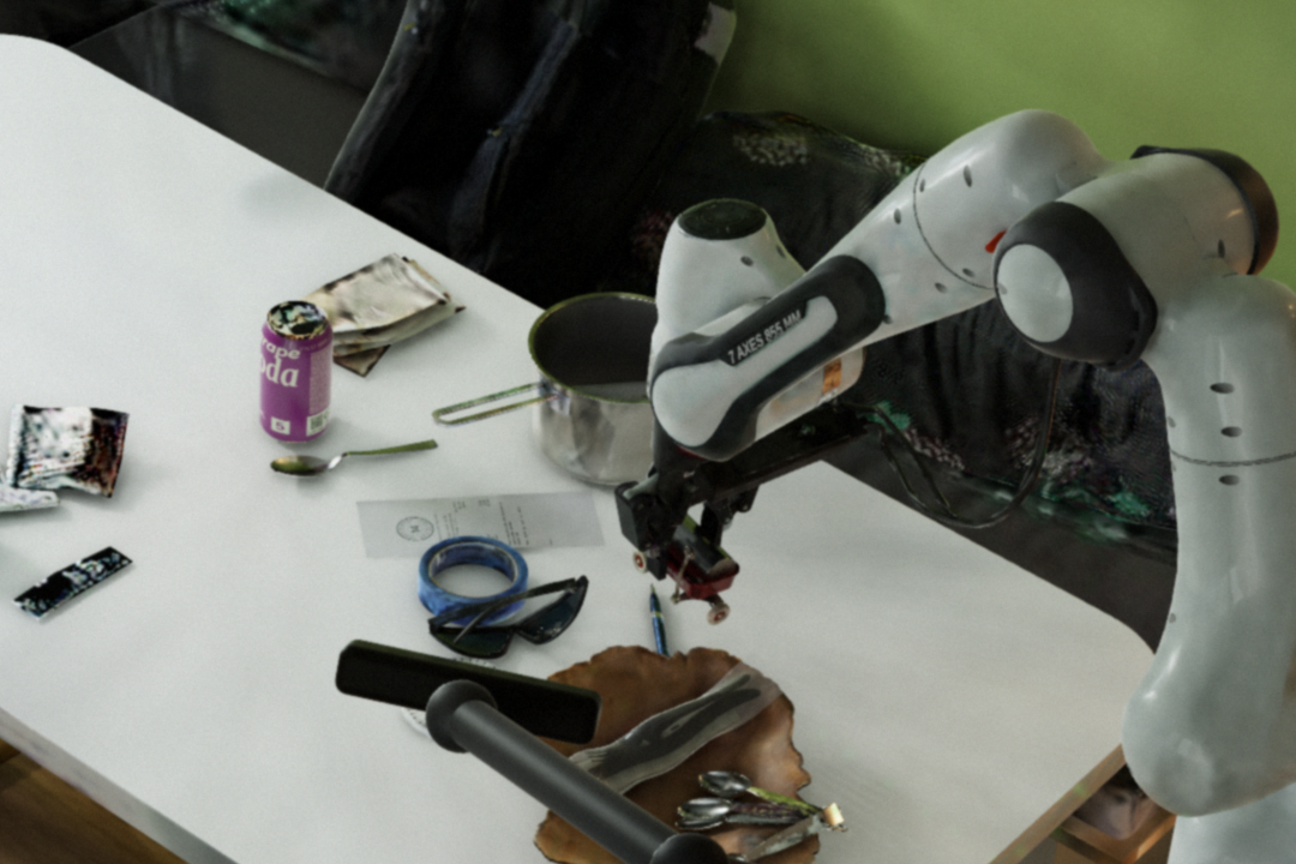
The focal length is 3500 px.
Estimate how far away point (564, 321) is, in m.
3.250
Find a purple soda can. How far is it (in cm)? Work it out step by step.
Location: (289, 396)
Edges: (293, 442), (298, 301)
Size in the image = sqrt((298 - 293)**2 + (442 - 301)**2) = 141 px
Real size ~ 13.0 cm
Distance = focal length * real size / size in the image = 3500 * 13.0 / 141 = 322.7 cm
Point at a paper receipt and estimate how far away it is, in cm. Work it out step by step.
Location: (501, 520)
Edges: (361, 529), (598, 517)
Size in the image = sqrt((598 - 361)**2 + (529 - 517)**2) = 237 px
Real size ~ 21.5 cm
Distance = focal length * real size / size in the image = 3500 * 21.5 / 237 = 317.5 cm
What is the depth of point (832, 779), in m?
2.908
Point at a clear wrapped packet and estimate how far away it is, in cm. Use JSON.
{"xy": [750, 695], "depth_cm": 291.2}
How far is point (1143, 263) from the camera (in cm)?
230.7
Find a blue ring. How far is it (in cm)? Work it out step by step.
Location: (468, 550)
Edges: (417, 584), (520, 555)
Size in the image = sqrt((520 - 417)**2 + (584 - 555)**2) = 107 px
Real size ~ 9.6 cm
Distance = focal length * real size / size in the image = 3500 * 9.6 / 107 = 314.0 cm
